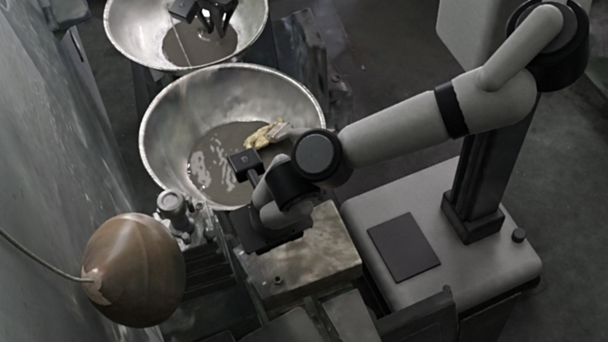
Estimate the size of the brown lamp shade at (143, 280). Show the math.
Actual size ≈ 14.2 cm
Opposite edges: (95, 232), (174, 311)
Size in the image = sqrt((174 - 95)^2 + (311 - 232)^2) = 112 px
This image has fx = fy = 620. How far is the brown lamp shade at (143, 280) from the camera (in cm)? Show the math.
Distance from the camera = focal length * actual size / size in the image = 620 * 14.2 / 112 = 78.6 cm
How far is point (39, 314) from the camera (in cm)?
59.3
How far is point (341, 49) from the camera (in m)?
2.524
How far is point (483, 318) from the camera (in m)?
1.407
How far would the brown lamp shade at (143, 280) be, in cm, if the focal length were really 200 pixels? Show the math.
Distance from the camera = focal length * actual size / size in the image = 200 * 14.2 / 112 = 25.4 cm
